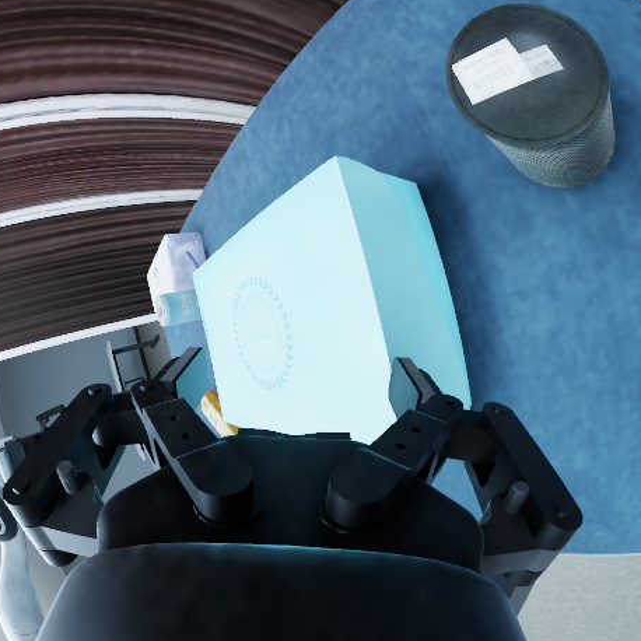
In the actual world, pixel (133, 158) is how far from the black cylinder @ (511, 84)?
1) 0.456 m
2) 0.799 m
2)
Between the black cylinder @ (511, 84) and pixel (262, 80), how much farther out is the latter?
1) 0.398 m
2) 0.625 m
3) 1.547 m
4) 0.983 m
1)
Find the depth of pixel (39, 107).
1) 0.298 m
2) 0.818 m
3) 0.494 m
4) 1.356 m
1)
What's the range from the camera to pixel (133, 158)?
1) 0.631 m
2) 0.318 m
1)
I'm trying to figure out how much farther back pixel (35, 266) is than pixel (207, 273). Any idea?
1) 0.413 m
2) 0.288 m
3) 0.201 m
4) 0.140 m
1)
